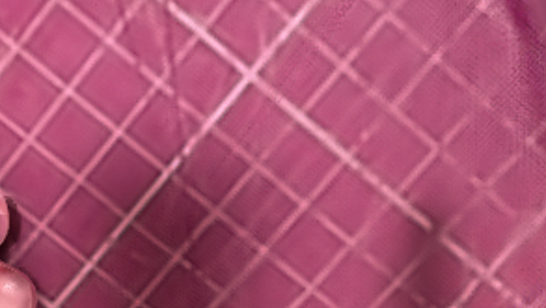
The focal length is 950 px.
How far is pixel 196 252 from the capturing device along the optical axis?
15.3 cm

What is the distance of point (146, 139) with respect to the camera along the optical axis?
0.489 ft

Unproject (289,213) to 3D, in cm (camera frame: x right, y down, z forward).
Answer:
(0.3, 1.0, 15.2)

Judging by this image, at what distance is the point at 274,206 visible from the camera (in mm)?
152

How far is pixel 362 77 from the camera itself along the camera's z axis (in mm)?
148

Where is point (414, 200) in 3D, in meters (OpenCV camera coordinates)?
(0.022, 0.007, 0.153)

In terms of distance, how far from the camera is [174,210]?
0.497 feet

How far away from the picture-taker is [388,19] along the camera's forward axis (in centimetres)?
14.7

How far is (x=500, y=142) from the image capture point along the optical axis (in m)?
0.151

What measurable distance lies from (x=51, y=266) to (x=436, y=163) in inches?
2.53

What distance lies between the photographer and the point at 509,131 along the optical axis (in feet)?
0.495

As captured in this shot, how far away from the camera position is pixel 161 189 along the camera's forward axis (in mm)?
151

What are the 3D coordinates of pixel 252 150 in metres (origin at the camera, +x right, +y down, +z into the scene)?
(-0.003, -0.001, 0.150)
